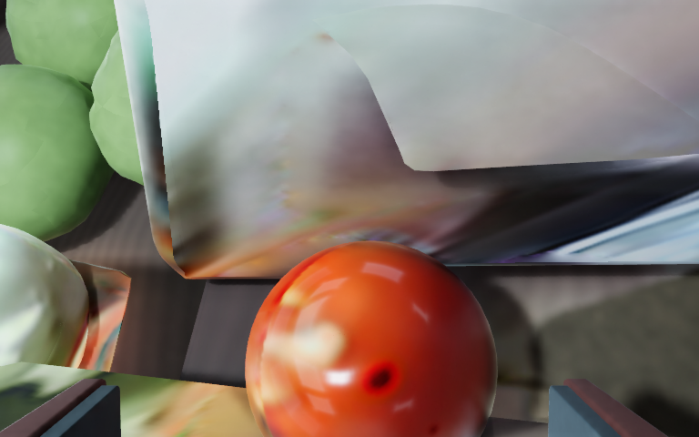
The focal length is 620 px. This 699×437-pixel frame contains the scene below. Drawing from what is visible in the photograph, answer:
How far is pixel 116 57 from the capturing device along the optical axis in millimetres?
307

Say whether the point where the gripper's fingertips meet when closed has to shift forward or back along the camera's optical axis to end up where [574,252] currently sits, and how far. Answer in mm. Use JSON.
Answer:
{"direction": "forward", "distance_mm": 31}

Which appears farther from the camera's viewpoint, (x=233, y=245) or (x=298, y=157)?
(x=233, y=245)

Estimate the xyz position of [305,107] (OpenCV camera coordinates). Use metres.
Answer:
(-0.008, -0.021, 0.116)

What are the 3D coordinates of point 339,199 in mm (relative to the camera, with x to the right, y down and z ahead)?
(-2, -4, 145)

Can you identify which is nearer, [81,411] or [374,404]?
[81,411]

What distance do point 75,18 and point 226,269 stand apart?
247mm

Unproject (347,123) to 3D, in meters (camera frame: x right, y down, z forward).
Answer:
(0.000, -0.018, 0.119)

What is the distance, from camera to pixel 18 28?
1.212 ft

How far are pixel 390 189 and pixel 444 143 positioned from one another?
26 mm

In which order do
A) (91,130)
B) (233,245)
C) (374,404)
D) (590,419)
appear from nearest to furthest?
(590,419)
(374,404)
(233,245)
(91,130)

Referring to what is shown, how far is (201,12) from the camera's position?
98mm

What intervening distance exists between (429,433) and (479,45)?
7.7 centimetres

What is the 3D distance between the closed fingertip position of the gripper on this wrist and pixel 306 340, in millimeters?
15

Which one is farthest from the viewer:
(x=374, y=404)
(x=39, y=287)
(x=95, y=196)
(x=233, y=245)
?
(x=95, y=196)

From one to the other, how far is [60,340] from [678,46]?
0.648 ft

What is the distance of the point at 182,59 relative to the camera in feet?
0.355

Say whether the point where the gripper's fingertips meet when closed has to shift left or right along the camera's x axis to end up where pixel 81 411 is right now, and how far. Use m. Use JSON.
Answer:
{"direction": "left", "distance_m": 0.040}

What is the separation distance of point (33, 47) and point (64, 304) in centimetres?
22.6

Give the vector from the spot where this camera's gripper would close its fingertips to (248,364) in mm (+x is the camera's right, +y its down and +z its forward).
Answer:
(-21, -5, 18)

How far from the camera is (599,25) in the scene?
0.093 meters

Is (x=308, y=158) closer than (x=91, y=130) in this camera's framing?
Yes

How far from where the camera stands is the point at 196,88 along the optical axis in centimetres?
11.5

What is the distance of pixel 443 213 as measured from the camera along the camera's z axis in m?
0.145

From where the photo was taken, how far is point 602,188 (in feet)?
0.426

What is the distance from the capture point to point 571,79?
0.102 meters

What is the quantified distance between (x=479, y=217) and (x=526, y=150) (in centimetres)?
3.2
